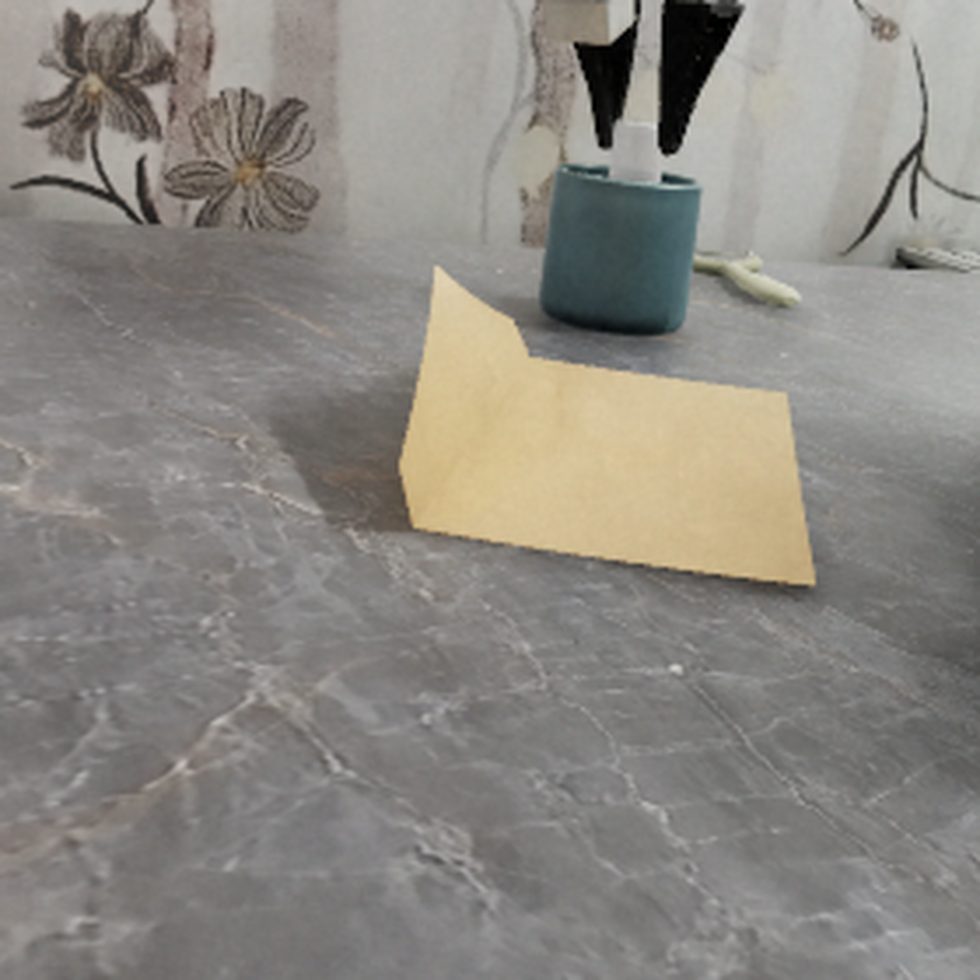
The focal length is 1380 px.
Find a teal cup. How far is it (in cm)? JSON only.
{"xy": [645, 253], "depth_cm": 65.4}
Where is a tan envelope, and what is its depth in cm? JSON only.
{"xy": [670, 439], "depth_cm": 49.2}
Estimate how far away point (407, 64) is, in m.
0.946
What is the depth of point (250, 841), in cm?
23.3
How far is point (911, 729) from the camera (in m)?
0.300
